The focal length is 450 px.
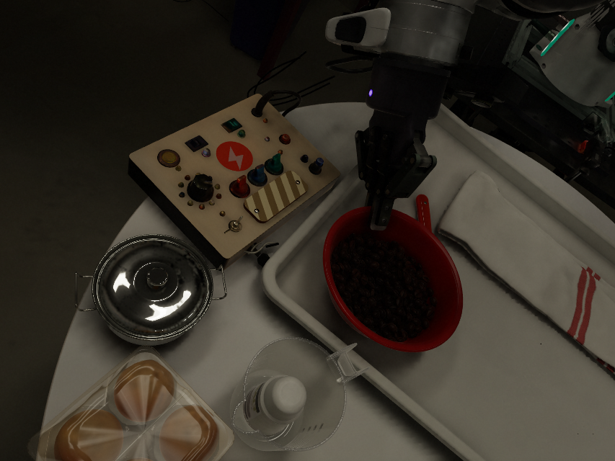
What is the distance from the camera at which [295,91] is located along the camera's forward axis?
5.808 feet

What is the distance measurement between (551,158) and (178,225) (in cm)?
66.7

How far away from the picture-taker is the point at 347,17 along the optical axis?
43.2 centimetres

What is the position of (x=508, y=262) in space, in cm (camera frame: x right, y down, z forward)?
(26.4, 4.2, 59.2)

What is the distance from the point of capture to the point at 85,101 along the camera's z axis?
4.561 feet

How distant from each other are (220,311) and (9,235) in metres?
0.941

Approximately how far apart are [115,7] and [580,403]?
1.820 m

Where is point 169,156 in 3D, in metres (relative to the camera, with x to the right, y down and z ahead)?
(-0.144, -0.077, 0.469)

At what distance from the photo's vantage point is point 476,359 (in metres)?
0.514

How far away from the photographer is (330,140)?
24.24 inches

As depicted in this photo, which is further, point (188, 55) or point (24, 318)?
point (188, 55)

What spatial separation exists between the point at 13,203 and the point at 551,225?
4.014ft

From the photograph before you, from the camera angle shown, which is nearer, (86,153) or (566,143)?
(566,143)

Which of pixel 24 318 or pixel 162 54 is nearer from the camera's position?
pixel 24 318

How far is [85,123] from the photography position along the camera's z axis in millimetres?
1352

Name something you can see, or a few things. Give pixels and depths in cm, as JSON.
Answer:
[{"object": "steel lidded dish", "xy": [130, 337], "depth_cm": 36.1}, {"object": "clear measuring cup", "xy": [287, 359], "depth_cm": 39.6}, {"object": "wooden busy board", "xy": [270, 166], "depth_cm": 50.8}]

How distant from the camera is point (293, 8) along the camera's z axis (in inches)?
58.41

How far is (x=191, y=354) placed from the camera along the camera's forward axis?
0.409 meters
